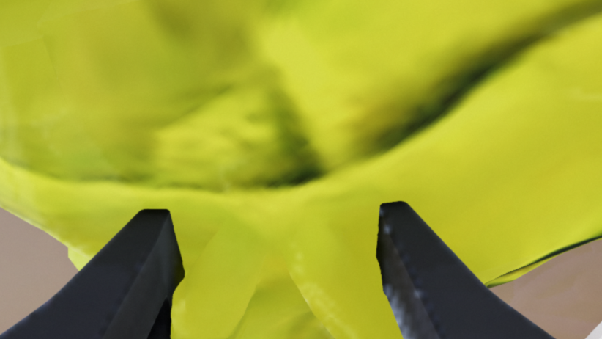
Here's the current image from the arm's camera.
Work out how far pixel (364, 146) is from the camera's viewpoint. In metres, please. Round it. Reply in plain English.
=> I'd say 0.10 metres.
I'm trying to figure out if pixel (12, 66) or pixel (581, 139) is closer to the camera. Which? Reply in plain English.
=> Pixel (12, 66) is closer.
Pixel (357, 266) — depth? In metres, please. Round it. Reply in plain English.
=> Around 0.10 metres.
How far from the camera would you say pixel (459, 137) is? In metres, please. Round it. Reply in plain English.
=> Roughly 0.10 metres from the viewpoint.
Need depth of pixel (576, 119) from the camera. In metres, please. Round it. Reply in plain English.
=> It's roughly 0.10 metres from the lens.
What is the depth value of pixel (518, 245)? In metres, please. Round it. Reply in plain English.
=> 0.12 metres.
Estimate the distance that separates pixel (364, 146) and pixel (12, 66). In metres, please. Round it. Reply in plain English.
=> It's about 0.04 metres.
